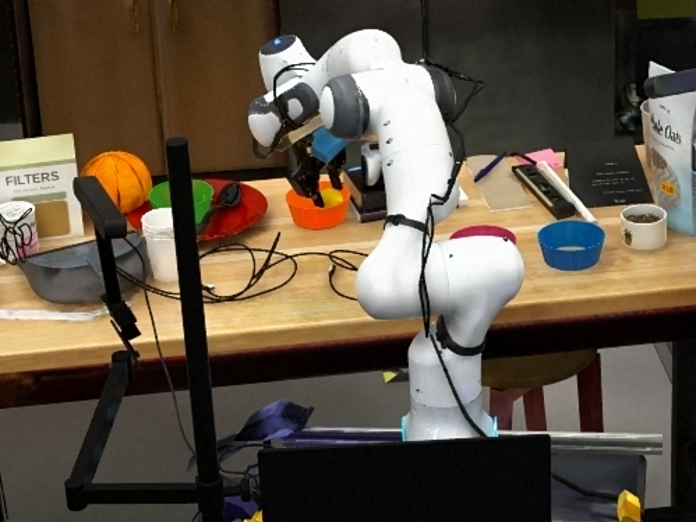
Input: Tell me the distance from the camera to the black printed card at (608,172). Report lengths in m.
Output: By my estimate, the black printed card at (608,172) is 4.25 m from the camera.
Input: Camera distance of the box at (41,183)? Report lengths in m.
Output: The photo places the box at (41,183) at a depth of 4.15 m.
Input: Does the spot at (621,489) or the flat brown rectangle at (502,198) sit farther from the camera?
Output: Of the spot at (621,489) and the flat brown rectangle at (502,198), the more remote from the camera is the flat brown rectangle at (502,198).
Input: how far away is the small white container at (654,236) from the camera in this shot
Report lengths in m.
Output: In camera coordinates, the small white container at (654,236) has a depth of 4.02 m.
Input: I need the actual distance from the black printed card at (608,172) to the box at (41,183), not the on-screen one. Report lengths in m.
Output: The segment joining the black printed card at (608,172) and the box at (41,183) has a length of 1.05 m.
